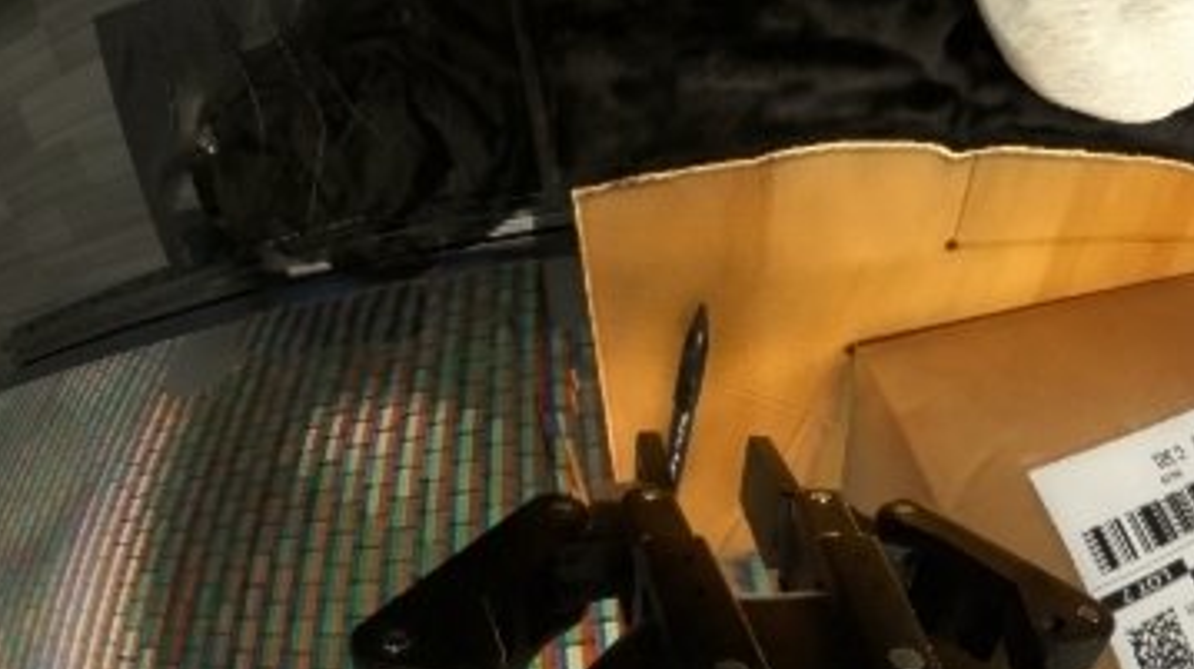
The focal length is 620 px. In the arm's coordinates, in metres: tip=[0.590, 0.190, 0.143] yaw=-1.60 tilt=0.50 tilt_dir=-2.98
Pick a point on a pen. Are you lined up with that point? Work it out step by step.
Pen: at (673, 447)
Going straight down, the gripper lands at: (663, 307)
Gap right in the picture ≈ 0.010 m
Gap up in the picture ≈ -0.070 m
Picture right, in the arm's axes = (cos(yaw), sin(yaw)) = (cos(-1.60), sin(-1.60)) = (-0.029, -1.000)
Picture up, in the arm's axes = (-sin(yaw), cos(yaw)) = (1.000, -0.029)
Move = gap right × picture right + gap up × picture up = 0.010 × (-0.029, -1.000) + (-0.070) × (1.000, -0.029) = (-0.070, -0.008) m
Goal = tip + move = (0.590, 0.190) + (-0.070, -0.008) = (0.520, 0.182) m
Distance to move = √((-0.070)² + (-0.008)²) = 0.070 m
Lined up (within 0.02 m)? 0.070 ≥ 0.02, so no
